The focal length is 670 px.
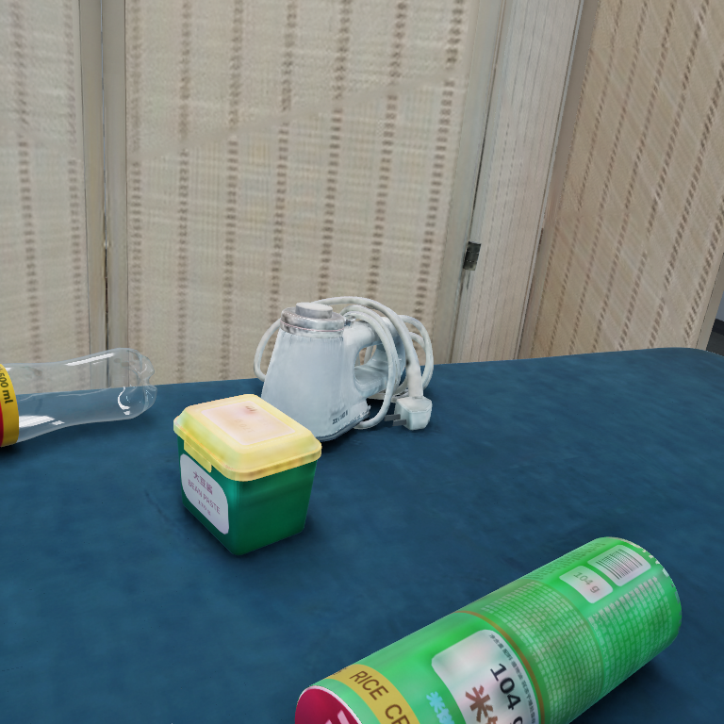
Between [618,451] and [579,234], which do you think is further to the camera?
[579,234]

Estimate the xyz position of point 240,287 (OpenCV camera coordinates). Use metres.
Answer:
(-0.164, -0.101, 0.907)

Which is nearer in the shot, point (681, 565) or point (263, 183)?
point (681, 565)

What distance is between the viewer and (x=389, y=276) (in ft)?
2.872

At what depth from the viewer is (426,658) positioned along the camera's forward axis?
0.271m

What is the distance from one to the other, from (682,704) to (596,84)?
1.161 m

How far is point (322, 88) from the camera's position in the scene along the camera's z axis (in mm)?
813

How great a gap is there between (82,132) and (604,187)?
0.951 metres

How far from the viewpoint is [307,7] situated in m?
0.786

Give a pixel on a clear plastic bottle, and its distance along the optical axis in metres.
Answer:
(26, 416), 0.495 metres

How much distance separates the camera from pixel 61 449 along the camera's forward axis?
20.45 inches

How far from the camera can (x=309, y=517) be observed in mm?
470

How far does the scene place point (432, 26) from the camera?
77.5 centimetres

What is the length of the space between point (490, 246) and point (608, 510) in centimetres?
52.6

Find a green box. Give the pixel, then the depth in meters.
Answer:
[212, 501], 0.422 meters

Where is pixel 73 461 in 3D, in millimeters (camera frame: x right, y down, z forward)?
(-217, 75, 505)

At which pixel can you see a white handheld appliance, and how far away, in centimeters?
(304, 364), 53.7 centimeters

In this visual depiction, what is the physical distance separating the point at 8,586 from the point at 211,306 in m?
0.584

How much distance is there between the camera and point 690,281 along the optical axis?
4.709ft

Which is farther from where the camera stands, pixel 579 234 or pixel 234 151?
pixel 579 234
